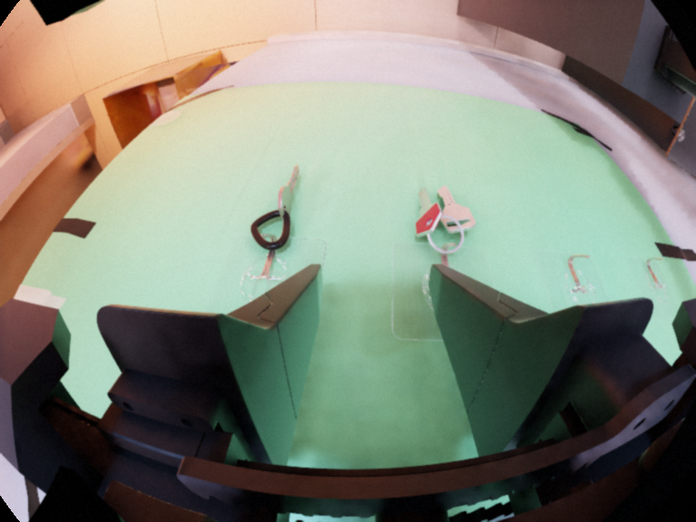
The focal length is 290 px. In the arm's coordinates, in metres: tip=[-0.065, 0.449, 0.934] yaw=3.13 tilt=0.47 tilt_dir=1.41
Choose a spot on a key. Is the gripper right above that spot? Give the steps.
Key: pixel (285, 207)
Where the gripper would land: (376, 26)
Error right in the image ≈ -0.055 m
Error up in the image ≈ -0.020 m
Image right, in the arm's axes = (cos(yaw), sin(yaw)) = (cos(3.13), sin(3.13)) = (-1.000, 0.012)
Image up, in the arm's axes = (-sin(yaw), cos(yaw)) = (-0.012, -1.000)
Move = error right * image right + error up * image up = -0.055 * (-1.000, 0.012) + (-0.020) * (-0.012, -1.000) = (0.055, 0.019) m
Target = tip + move = (-0.065, 0.449) + (0.055, 0.019) = (-0.010, 0.468) m
Distance to move = sqrt(0.055^2 + 0.019^2) = 0.058 m
Lined up (within 0.02 m)? 0.058 >= 0.02, so no
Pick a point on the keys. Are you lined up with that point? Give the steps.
Keys: pixel (452, 210)
Where the gripper would land: (376, 26)
Error right in the image ≈ 0.046 m
Error up in the image ≈ -0.017 m
Image right, in the arm's axes = (cos(yaw), sin(yaw)) = (cos(3.13), sin(3.13)) = (-1.000, 0.012)
Image up, in the arm's axes = (-sin(yaw), cos(yaw)) = (-0.012, -1.000)
Move = error right * image right + error up * image up = 0.046 * (-1.000, 0.012) + (-0.017) * (-0.012, -1.000) = (-0.046, 0.018) m
Target = tip + move = (-0.065, 0.449) + (-0.046, 0.018) = (-0.111, 0.467) m
Distance to move = sqrt((-0.046)^2 + 0.018^2) = 0.049 m
Lined up (within 0.02 m)? 0.049 >= 0.02, so no
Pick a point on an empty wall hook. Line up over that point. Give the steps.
Empty wall hook: pixel (574, 289)
Where the gripper would land: (376, 26)
Error right in the image ≈ 0.121 m
Error up in the image ≈ -0.024 m
Image right, in the arm's axes = (cos(yaw), sin(yaw)) = (cos(3.13), sin(3.13)) = (-1.000, 0.012)
Image up, in the arm's axes = (-sin(yaw), cos(yaw)) = (-0.012, -1.000)
Move = error right * image right + error up * image up = 0.121 * (-1.000, 0.012) + (-0.024) * (-0.012, -1.000) = (-0.121, 0.025) m
Target = tip + move = (-0.065, 0.449) + (-0.121, 0.025) = (-0.186, 0.474) m
Distance to move = sqrt((-0.121)^2 + 0.025^2) = 0.124 m
Lined up already (within 0.02 m)? 0.124 >= 0.02, so no
